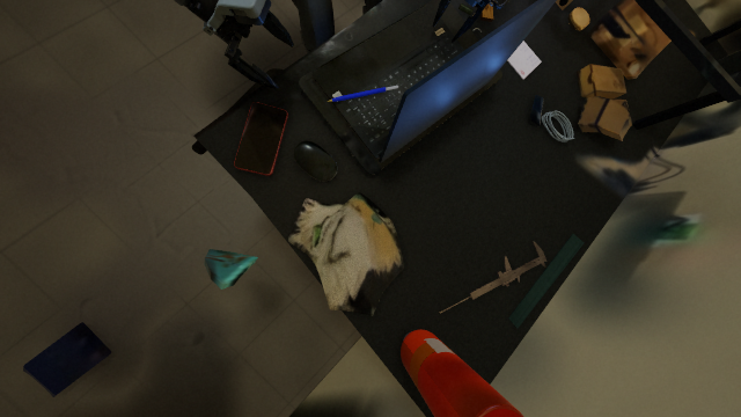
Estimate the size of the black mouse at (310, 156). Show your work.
True size ≈ 9.8 cm
Opposite edges: (298, 144), (332, 178)
Apparent size = √((332 - 298)² + (178 - 144)²) = 48 px
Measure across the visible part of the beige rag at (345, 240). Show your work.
True size ≈ 23.4 cm
Opposite edges: (322, 202), (380, 297)
Apparent size = √((380 - 322)² + (297 - 202)²) = 111 px
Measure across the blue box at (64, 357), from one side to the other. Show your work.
True size ≈ 17.0 cm
Opposite edges: (53, 342), (79, 377)
Apparent size = √((79 - 53)² + (377 - 342)²) = 44 px
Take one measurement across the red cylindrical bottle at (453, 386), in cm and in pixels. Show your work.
True size ≈ 7.9 cm
Opposite edges: (431, 411), (471, 368)
Apparent size = √((471 - 431)² + (411 - 368)²) = 59 px
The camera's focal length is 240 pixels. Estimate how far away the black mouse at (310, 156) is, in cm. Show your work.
Depth = focal length × true size / apparent size = 240 × 9.8 / 48 = 49.0 cm
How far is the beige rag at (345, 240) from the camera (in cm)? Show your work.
Depth = focal length × true size / apparent size = 240 × 23.4 / 111 = 50.6 cm
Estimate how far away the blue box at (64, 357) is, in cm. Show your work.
Depth = focal length × true size / apparent size = 240 × 17.0 / 44 = 92.7 cm
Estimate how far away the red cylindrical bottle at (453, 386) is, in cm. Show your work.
Depth = focal length × true size / apparent size = 240 × 7.9 / 59 = 32.1 cm
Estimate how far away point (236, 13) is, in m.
0.315
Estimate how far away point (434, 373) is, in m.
0.351
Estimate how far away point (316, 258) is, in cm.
48.3
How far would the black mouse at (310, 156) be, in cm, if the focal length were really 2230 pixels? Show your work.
Depth = focal length × true size / apparent size = 2230 × 9.8 / 48 = 455.3 cm
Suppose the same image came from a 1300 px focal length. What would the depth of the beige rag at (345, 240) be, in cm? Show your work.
Depth = focal length × true size / apparent size = 1300 × 23.4 / 111 = 274.1 cm
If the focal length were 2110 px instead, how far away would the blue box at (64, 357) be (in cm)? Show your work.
Depth = focal length × true size / apparent size = 2110 × 17.0 / 44 = 815.2 cm
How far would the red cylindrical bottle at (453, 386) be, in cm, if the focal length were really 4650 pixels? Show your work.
Depth = focal length × true size / apparent size = 4650 × 7.9 / 59 = 622.6 cm
